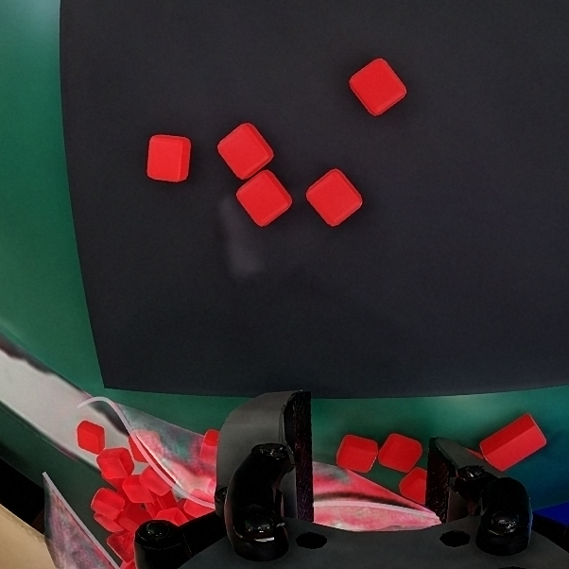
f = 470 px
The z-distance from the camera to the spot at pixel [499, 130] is 113 millimetres.
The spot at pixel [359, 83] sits 108 millimetres from the camera.
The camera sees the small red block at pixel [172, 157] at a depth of 122 millimetres.
